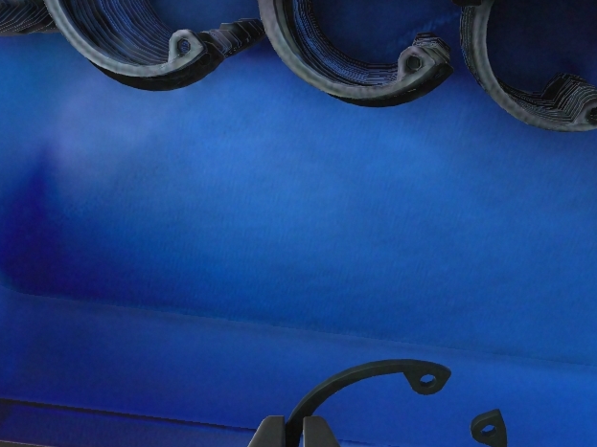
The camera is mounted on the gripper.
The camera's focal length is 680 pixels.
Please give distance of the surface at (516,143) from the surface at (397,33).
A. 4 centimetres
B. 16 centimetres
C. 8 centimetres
A
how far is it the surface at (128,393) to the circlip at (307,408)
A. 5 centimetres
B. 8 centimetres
B
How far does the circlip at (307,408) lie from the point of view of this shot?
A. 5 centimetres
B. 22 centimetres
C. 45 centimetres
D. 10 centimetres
D
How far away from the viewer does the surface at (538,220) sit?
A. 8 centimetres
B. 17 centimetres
B
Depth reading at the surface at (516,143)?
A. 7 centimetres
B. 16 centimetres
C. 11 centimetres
B
